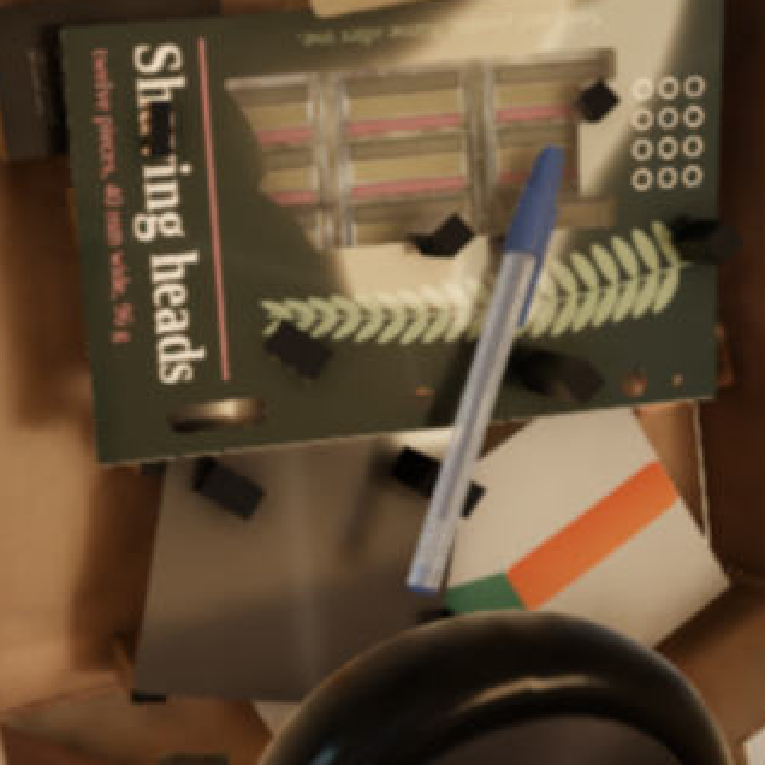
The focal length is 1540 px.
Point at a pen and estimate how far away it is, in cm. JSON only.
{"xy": [475, 417], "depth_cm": 46.4}
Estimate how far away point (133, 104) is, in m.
0.445
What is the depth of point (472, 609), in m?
0.522
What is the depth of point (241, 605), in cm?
49.5
